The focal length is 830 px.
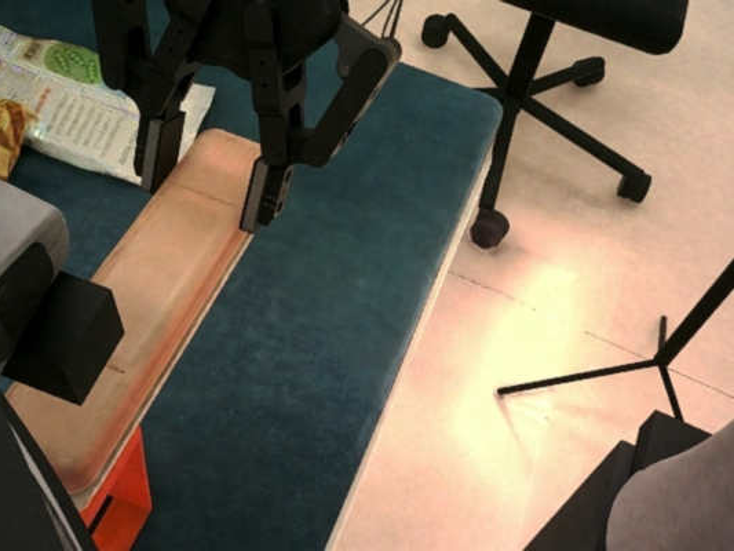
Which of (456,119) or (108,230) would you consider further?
(456,119)

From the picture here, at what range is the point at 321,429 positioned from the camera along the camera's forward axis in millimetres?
524

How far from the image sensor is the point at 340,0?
33.8cm

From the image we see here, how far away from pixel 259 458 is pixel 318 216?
0.20 metres

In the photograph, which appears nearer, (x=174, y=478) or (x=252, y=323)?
(x=174, y=478)

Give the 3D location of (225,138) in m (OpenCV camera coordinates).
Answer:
(-0.070, -0.067, 0.407)

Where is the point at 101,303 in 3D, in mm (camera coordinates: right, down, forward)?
(-71, 7, 220)

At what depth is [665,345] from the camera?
50.51 inches

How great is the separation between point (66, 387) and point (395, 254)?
1.357 feet

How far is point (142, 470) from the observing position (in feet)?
1.42

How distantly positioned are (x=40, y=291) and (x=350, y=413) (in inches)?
13.41

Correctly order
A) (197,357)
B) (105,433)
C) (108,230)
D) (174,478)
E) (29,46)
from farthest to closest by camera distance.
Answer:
(29,46), (108,230), (197,357), (174,478), (105,433)

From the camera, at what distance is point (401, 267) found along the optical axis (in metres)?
0.61

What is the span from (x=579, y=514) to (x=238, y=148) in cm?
35.9

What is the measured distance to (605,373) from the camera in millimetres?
1345

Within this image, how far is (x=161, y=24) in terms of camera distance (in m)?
0.74

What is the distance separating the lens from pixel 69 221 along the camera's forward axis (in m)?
0.59

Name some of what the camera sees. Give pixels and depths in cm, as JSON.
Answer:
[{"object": "black tripod stand", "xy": [720, 284], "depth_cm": 114.8}, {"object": "office chair", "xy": [489, 225], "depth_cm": 155.9}]
